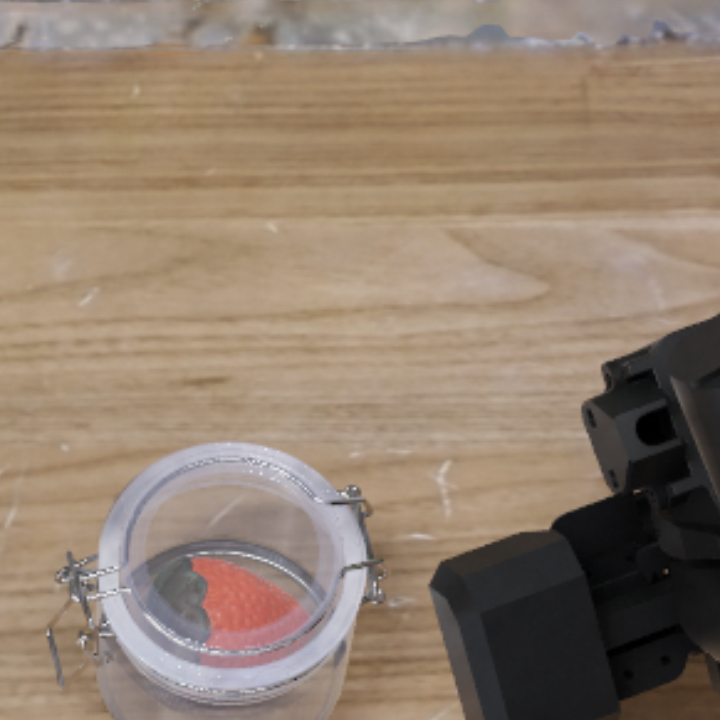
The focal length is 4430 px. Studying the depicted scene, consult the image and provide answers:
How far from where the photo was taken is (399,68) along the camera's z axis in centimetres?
151.4

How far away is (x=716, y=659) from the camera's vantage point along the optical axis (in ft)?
4.224

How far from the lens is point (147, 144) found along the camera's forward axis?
1.495 m

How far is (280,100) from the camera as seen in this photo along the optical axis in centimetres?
150.6

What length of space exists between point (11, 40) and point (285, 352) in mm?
149

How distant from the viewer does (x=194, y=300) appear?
1.470m

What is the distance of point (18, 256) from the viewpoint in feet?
4.836

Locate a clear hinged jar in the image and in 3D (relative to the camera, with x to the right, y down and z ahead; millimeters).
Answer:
(216,577), at (-43, 65, 1331)

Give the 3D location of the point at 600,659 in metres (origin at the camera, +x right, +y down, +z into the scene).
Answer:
(0.069, 0.087, 1.276)

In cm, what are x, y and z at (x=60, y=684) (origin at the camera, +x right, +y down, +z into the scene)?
(-9.3, 10.1, 137.5)

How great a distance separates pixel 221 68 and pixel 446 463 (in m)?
0.165

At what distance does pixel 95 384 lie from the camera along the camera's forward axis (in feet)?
4.772

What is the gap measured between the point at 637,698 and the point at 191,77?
0.268m

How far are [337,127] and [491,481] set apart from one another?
14.0 centimetres

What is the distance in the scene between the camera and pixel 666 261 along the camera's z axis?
1.486 meters
